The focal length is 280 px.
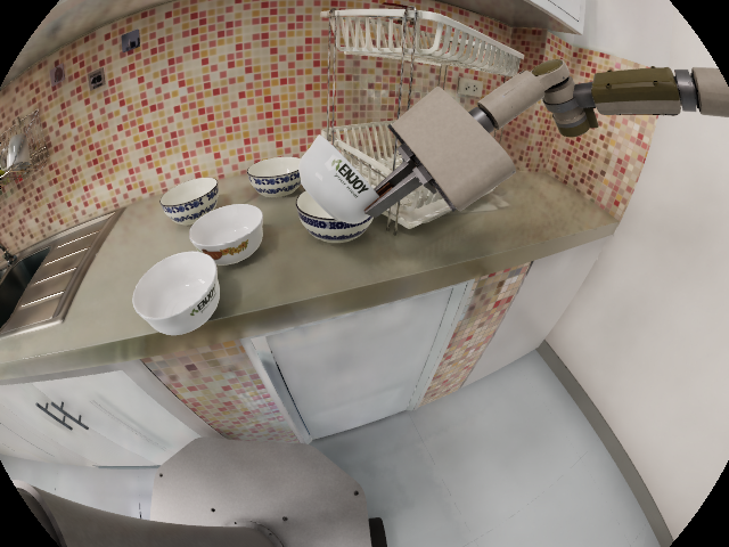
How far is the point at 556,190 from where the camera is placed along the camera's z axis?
2.762ft

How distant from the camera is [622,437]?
0.72 metres

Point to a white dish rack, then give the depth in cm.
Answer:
(513,68), 47.5 cm

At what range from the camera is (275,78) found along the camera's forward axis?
64.9cm

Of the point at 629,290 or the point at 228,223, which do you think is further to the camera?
the point at 629,290

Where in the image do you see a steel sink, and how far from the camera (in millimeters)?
(54, 288), 394 millimeters

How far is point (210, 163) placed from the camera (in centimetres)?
73.6

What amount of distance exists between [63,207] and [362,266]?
106.7cm

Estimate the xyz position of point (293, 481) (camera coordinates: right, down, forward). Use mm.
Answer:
(-173, 504, 540)

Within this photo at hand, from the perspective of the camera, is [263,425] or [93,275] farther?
[263,425]

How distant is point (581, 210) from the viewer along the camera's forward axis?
2.428ft

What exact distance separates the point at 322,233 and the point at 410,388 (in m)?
0.65

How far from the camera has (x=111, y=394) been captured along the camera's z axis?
40.8 centimetres

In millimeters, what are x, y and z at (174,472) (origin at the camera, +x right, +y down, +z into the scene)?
(-505, 529, 498)

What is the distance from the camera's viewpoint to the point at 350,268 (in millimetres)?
472

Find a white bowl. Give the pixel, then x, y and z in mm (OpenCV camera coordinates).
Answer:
(340, 186), at (-29, -104, 327)

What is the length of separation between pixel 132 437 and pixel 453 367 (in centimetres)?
107.4

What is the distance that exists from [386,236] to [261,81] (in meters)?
0.59

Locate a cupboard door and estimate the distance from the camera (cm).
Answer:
(352,374), 67.7 cm

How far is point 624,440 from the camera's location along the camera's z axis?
705 millimetres

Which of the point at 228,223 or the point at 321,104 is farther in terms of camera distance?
the point at 321,104
